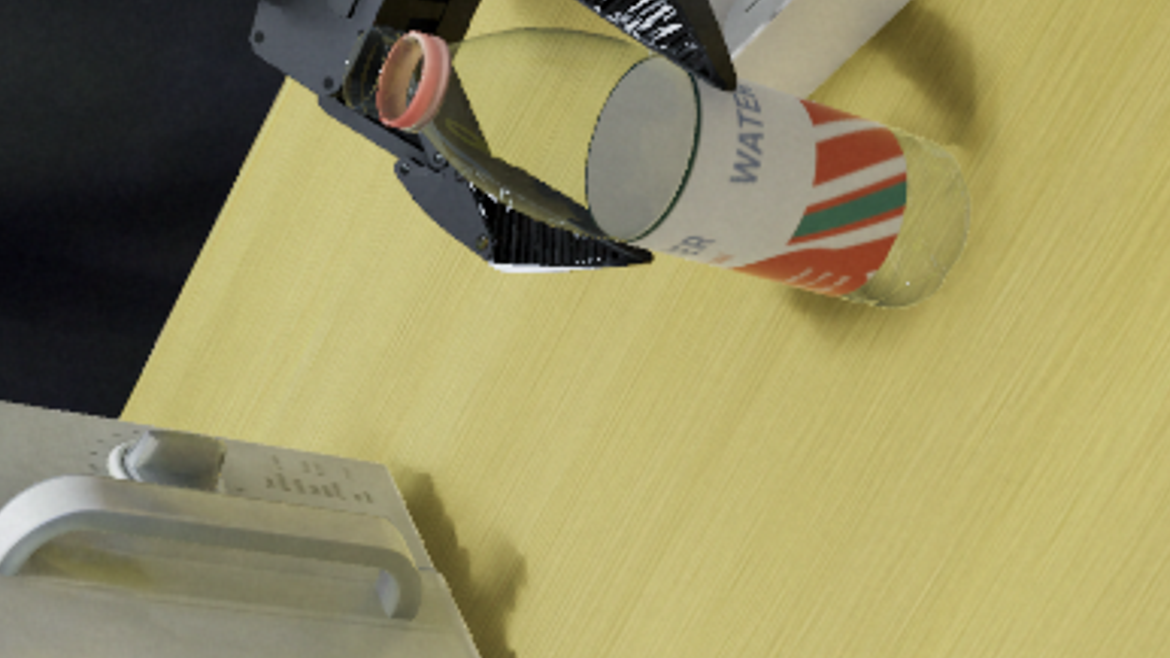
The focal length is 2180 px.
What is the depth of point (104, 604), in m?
0.82
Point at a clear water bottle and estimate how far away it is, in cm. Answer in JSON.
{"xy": [762, 213], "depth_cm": 72.2}
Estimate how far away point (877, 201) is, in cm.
74.9
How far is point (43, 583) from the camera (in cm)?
81.2
